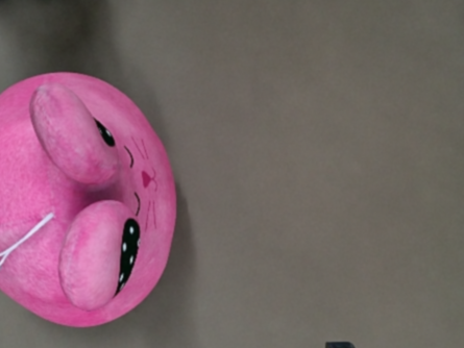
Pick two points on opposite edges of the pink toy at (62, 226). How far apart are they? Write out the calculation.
Physical span ≈ 17.8 cm
Opposite edges: (44, 318), (93, 77)
Span in the image = sqrt((93 - 44)^2 + (318 - 77)^2) = 246 px
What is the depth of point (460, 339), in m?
0.479
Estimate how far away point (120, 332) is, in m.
0.427
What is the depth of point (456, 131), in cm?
51.2
